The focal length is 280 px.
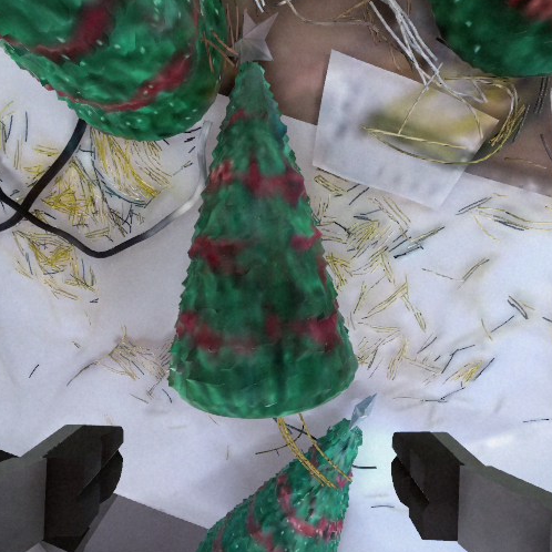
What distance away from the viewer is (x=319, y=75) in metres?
0.16

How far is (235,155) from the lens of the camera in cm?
13.4

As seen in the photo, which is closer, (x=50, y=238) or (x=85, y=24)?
(x=85, y=24)

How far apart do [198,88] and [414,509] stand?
0.19 meters

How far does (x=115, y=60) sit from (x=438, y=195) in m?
0.17

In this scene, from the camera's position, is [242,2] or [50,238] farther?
[50,238]

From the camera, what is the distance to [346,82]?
0.15m

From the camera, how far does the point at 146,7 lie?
10.4 cm

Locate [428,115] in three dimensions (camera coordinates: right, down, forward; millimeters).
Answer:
(82, -86, 152)

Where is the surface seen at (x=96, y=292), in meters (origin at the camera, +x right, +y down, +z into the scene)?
(-0.138, 0.012, 0.221)

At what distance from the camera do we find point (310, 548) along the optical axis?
0.623 feet

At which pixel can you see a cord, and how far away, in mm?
(163,223), 190 mm

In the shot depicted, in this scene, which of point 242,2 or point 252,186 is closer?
point 252,186

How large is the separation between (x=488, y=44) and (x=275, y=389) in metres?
0.18

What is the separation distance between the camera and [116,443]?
0.259 ft

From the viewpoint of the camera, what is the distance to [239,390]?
0.11 m

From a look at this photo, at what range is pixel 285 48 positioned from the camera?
157 mm

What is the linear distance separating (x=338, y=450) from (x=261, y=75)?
0.24 metres
